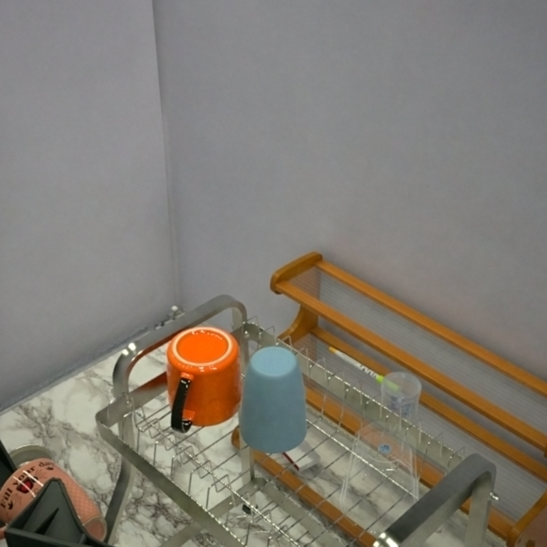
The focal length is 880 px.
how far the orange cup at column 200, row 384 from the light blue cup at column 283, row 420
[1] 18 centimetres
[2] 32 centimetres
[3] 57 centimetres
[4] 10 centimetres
[4]
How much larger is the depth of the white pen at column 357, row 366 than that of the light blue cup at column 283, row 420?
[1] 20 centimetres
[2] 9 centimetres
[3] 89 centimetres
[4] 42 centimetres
[4]
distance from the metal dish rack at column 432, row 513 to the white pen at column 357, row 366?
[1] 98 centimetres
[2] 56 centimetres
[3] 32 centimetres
[2]
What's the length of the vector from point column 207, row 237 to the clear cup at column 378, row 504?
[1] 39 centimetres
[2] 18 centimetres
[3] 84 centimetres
[3]
